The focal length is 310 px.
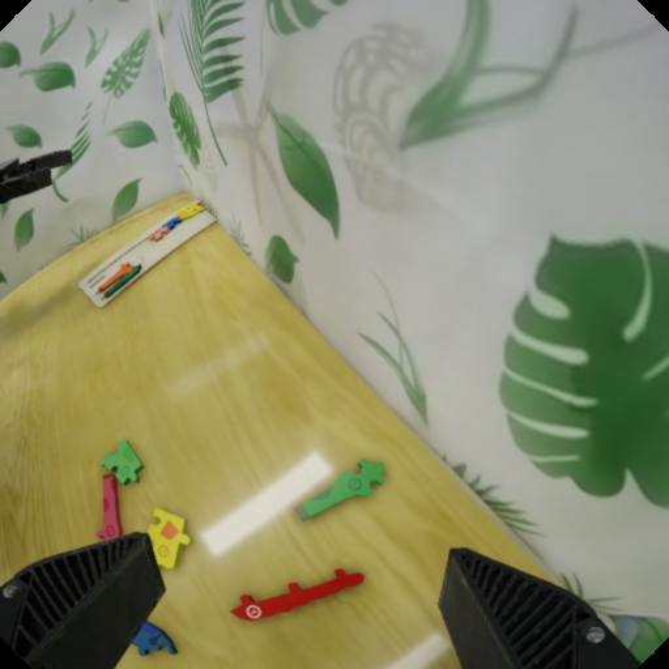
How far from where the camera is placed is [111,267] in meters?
0.454

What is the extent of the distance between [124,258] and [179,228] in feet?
0.392

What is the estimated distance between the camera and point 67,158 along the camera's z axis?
31.4 cm

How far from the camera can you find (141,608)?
0.053 metres

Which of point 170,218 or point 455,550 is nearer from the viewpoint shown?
point 455,550

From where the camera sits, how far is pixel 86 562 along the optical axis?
0.050 metres

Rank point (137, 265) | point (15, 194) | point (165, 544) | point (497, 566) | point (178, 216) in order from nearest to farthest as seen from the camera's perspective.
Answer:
1. point (497, 566)
2. point (165, 544)
3. point (15, 194)
4. point (137, 265)
5. point (178, 216)

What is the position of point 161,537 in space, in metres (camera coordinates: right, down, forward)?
(-0.146, 0.172, 0.195)

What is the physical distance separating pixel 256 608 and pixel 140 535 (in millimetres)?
175

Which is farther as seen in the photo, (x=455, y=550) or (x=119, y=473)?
(x=119, y=473)

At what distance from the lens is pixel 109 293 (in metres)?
0.395

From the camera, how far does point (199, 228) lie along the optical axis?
0.508m

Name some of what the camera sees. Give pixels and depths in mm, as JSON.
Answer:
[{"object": "wooden puzzle board", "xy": [136, 251], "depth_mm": 479}]

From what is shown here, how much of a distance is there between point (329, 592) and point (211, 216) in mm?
600

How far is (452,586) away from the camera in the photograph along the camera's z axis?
6.2 cm

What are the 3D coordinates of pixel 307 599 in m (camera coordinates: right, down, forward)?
(-0.020, 0.196, 0.172)

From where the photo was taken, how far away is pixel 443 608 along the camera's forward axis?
0.064 meters

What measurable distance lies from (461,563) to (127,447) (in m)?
0.307
